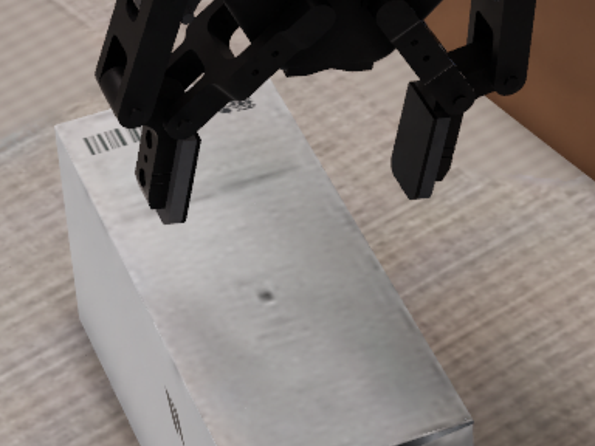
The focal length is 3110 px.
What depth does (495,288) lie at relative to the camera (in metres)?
1.225

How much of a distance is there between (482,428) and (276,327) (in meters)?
0.132

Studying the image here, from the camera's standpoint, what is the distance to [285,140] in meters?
1.143

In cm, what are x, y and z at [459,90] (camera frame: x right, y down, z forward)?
(5.5, -4.5, 105.4)

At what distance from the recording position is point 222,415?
1.040 m

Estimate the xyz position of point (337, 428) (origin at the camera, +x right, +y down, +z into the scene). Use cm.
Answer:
(1.3, 6.8, 103.4)

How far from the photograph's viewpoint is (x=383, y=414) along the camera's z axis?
1.037 m

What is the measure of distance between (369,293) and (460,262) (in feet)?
0.529

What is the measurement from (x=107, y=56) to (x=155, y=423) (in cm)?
17.0

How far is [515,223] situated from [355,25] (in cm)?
25.1

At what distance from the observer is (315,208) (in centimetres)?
111.5

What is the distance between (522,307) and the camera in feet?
3.990

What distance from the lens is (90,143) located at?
45.15 inches

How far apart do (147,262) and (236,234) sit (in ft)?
0.110

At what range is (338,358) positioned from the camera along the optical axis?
105.8cm

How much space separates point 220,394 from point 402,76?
309 mm

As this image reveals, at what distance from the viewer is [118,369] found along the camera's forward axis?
1169mm

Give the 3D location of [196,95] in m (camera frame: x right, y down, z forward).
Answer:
(-0.033, -0.042, 1.012)
